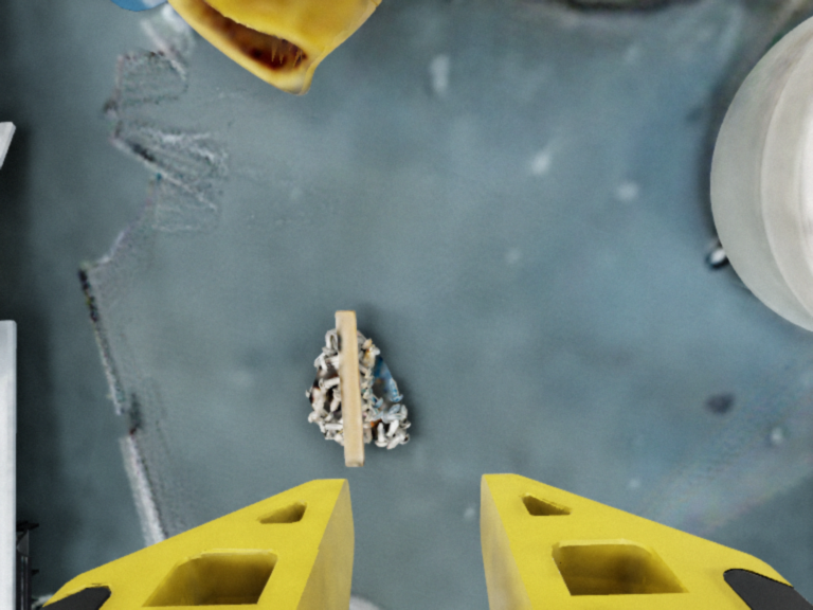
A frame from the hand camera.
vertical gripper-frame offset to the surface at x=360, y=117?
Answer: Up: 31 mm.
How far apart sideways are the gripper tips and the wooden stick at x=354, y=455, and in what direction?
Answer: Left: 16 mm.
What's the depth to the wooden stick?
Answer: 181 mm.
Would moving the gripper 100 mm in its pointing direction leave it still before the surface at x=589, y=426? (yes/no)
Answer: No.
how far is the hand from the surface at x=438, y=446 at the finger tips
Answer: 100 mm.
what's the forward distance to the surface at x=360, y=117 from the fingertips along the gripper's pointing direction
Answer: 114 mm.
gripper axis vs the surface at x=589, y=426: inside 39 mm? (yes/no)
Answer: No.
